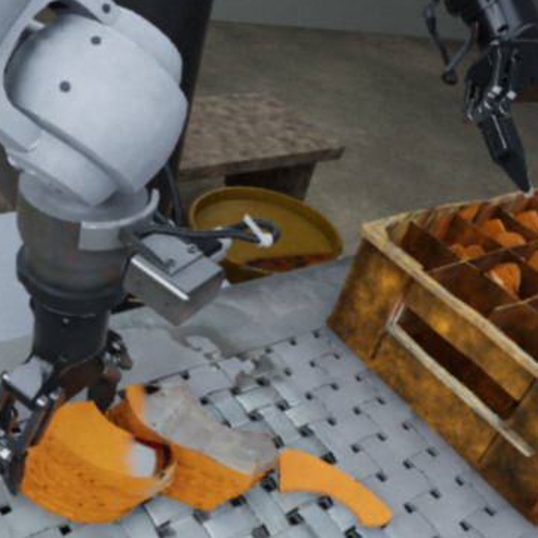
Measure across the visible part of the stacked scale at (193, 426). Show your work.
Actual size ~ 11.9 cm
Opposite edges: (135, 385), (258, 466)
Size in the image = sqrt((258 - 135)**2 + (466 - 385)**2) = 147 px
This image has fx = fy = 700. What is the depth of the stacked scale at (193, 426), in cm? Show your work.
Distance from the camera = focal length * actual size / size in the image = 700 * 11.9 / 147 = 56.7 cm
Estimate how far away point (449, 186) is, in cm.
199.2
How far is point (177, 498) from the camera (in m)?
0.548
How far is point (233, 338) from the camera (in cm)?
71.7
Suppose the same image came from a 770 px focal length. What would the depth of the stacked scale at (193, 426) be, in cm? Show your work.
Distance from the camera = focal length * actual size / size in the image = 770 * 11.9 / 147 = 62.3 cm
